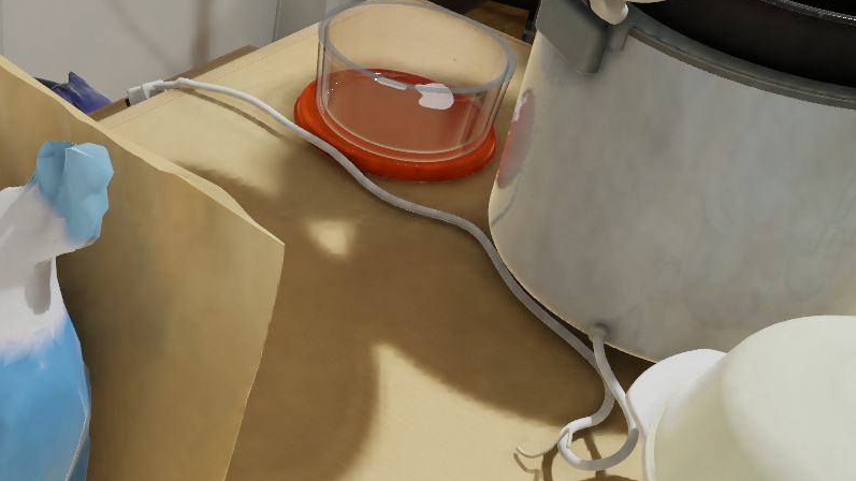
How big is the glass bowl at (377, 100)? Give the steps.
Physical size ~ 13.9 cm
Edge pixels: (316, 63), (502, 100)
Apparent size = sqrt((502 - 316)**2 + (100 - 63)**2) = 190 px
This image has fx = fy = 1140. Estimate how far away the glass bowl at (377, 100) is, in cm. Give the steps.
Depth = focal length * physical size / apparent size = 1140 * 13.9 / 190 = 83.4 cm
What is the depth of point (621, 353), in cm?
72.1
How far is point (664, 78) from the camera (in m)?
0.592
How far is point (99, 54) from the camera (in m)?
2.155
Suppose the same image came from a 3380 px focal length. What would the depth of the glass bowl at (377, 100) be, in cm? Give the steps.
Depth = focal length * physical size / apparent size = 3380 * 13.9 / 190 = 247.3 cm
